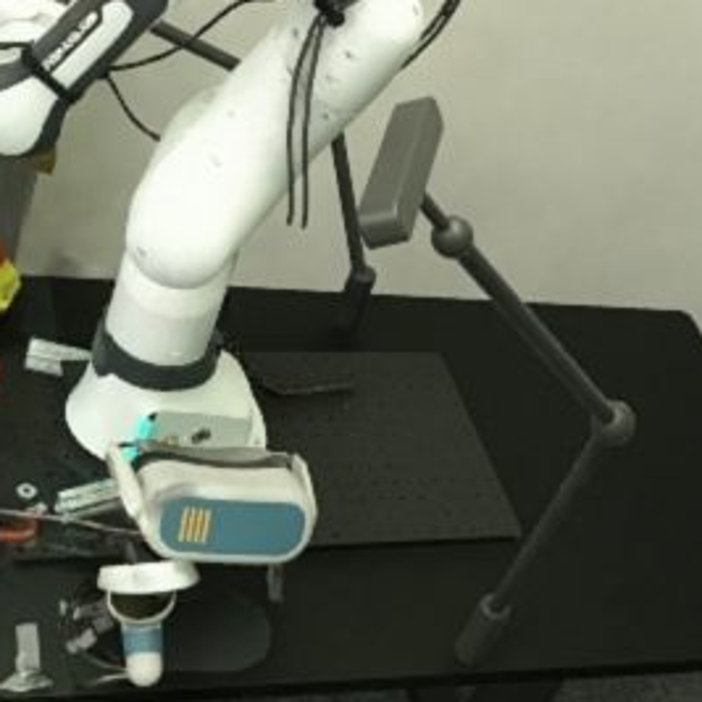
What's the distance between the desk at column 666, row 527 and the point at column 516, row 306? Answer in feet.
2.9 feet
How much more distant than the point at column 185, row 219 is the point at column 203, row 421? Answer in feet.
0.9 feet
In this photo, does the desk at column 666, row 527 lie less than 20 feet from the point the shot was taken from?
Yes
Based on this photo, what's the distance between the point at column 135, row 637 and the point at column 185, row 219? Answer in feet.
1.4 feet
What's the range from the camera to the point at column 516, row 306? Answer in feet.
4.6 feet
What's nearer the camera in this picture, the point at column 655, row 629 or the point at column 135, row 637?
The point at column 135, row 637
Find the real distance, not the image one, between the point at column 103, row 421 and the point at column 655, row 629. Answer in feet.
2.2 feet
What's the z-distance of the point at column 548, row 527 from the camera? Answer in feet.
5.7 feet
